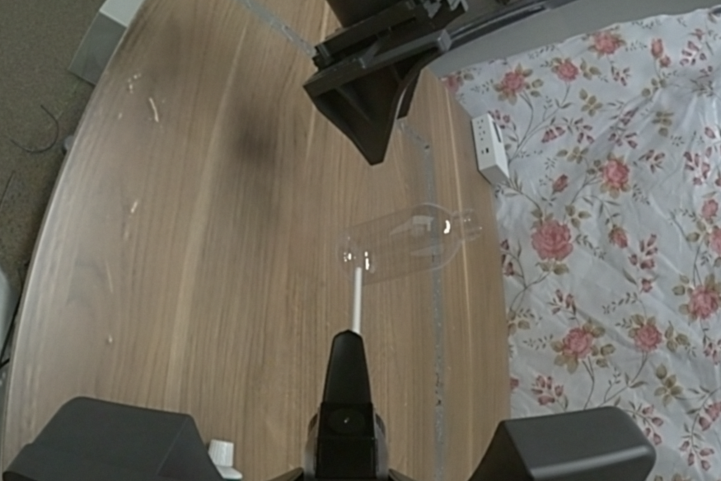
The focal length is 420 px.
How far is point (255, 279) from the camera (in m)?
0.33
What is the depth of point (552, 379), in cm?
65.2
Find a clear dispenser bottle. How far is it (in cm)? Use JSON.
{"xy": [396, 257], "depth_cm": 36.1}
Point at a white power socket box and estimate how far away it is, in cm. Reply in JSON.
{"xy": [485, 151], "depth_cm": 80.3}
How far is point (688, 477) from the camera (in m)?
0.43
